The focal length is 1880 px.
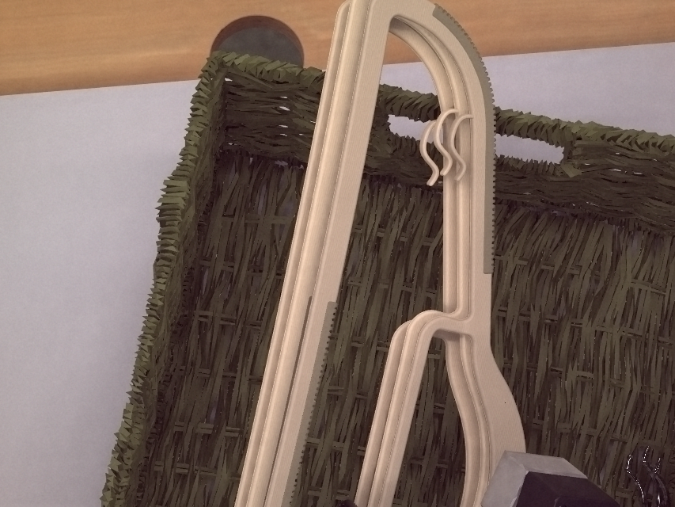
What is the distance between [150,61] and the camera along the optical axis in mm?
995

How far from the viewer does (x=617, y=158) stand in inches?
33.68

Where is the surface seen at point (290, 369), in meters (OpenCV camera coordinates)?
(-0.020, 0.049, 0.803)

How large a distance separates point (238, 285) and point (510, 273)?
13.5 cm

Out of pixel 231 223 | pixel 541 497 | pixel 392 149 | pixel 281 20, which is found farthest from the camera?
pixel 281 20

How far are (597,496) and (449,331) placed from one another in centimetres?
14.6

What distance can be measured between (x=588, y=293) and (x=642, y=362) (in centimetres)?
4.3

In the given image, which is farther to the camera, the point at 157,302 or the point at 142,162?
the point at 142,162

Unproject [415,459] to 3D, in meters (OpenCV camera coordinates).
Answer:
(0.037, 0.099, 0.907)

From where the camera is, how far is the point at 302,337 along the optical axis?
803 mm

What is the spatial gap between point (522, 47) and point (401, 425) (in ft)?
0.87

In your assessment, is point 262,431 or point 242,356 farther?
point 242,356

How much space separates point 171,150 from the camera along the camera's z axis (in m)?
0.96

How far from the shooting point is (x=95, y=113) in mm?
962

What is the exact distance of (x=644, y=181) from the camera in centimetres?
88.1

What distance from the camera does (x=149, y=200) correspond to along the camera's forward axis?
949 mm

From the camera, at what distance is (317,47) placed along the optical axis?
99.9 cm

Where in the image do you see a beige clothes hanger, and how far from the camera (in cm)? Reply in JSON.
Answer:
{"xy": [494, 388], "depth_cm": 84.1}
